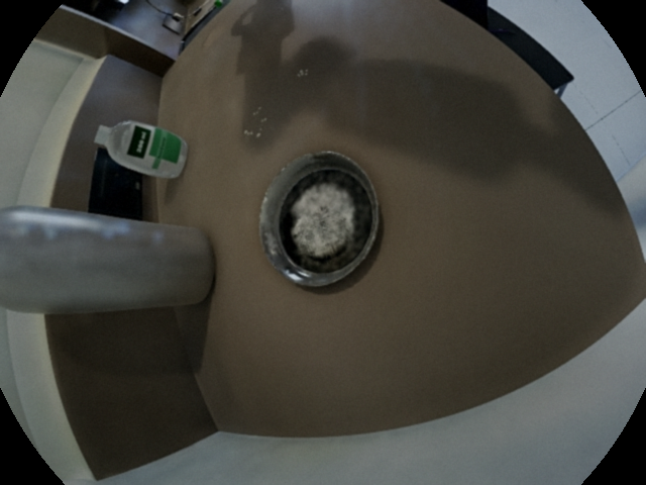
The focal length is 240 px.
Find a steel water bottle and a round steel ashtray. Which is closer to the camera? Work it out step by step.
Steel water bottle: at (127, 253), depth: about 15.5 cm
Round steel ashtray: at (309, 205), depth: about 18.5 cm
Depths: 15.5 < 18.5
Closer: steel water bottle
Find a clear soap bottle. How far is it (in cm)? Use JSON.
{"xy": [171, 156], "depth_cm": 26.9}
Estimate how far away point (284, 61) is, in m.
0.221
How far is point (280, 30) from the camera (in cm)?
23.4
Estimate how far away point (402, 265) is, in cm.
15.2
